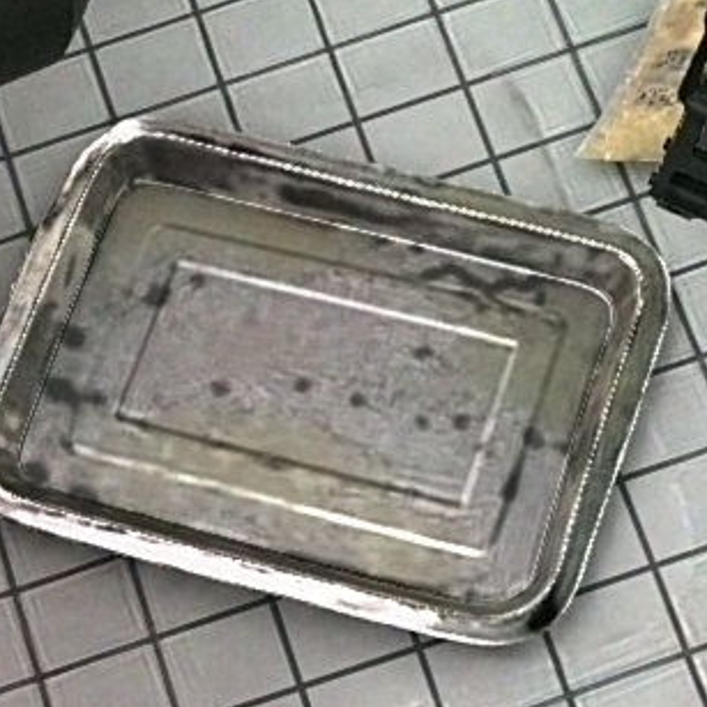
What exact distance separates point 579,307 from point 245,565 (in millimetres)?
172

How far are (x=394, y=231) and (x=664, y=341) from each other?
0.119 m

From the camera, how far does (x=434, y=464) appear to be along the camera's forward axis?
3.807ft

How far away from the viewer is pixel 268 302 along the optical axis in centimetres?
120.1

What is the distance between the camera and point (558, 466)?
115.4 cm

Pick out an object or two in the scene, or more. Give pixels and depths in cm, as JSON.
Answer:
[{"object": "metal tray", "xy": [339, 358], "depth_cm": 118.6}]

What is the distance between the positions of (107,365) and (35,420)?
0.036 m

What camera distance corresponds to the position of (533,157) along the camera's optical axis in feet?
4.010

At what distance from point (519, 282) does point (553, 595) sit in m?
0.142

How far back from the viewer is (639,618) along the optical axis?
3.698 ft

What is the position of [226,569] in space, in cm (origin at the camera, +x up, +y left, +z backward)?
(-8.3, 4.9, -113.6)

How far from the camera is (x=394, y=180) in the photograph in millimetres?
1204

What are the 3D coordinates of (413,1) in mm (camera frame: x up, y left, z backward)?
(149, -25, -1263)

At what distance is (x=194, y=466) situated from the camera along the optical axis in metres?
1.172

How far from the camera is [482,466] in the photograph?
115.7 cm
